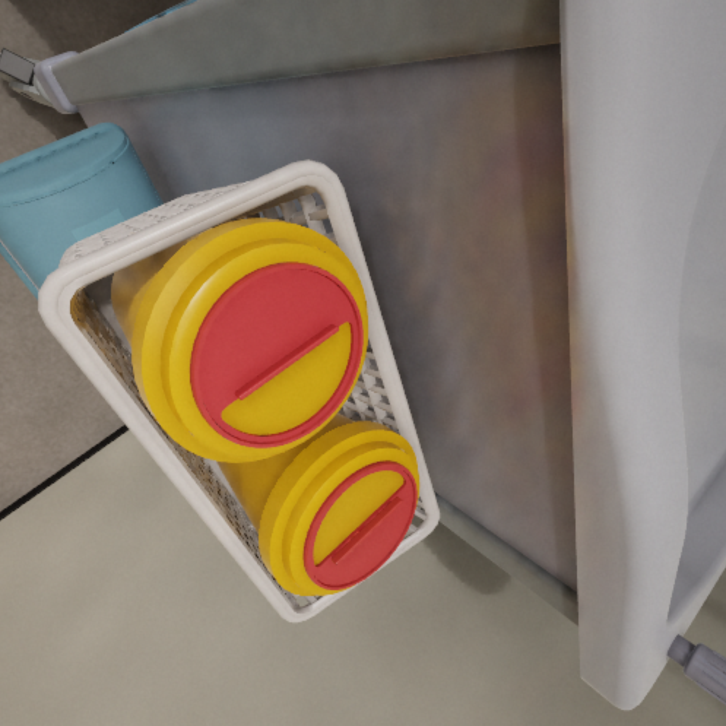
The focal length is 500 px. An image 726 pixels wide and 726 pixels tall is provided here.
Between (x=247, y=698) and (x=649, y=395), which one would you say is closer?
(x=649, y=395)

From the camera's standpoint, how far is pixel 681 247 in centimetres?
17.4

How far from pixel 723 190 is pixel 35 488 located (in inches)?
45.32

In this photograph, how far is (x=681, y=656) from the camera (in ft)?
1.17

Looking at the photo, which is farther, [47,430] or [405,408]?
[47,430]

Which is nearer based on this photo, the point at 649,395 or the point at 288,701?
the point at 649,395

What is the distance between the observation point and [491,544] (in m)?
0.42

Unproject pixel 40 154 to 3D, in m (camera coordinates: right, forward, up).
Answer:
(-0.289, 0.444, 0.187)

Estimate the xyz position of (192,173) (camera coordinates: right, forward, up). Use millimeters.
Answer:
(-159, 461, 177)

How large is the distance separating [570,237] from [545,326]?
85 millimetres

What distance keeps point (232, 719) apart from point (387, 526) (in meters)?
0.40

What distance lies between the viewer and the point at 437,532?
66.1cm

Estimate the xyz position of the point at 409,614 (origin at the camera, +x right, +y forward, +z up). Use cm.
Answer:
(5.6, 59.2, -30.0)

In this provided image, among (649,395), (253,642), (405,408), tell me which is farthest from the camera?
(253,642)

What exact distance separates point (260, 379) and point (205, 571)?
603 millimetres

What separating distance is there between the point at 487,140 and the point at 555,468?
190 millimetres

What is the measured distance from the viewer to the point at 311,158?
298 millimetres

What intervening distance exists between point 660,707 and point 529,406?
1.299ft

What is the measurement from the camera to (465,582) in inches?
23.69

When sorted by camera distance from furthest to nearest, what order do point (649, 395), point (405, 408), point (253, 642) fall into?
point (253, 642)
point (405, 408)
point (649, 395)

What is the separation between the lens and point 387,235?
0.935 ft

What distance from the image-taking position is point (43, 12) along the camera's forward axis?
29.68 inches

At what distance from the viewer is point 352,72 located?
0.757 ft
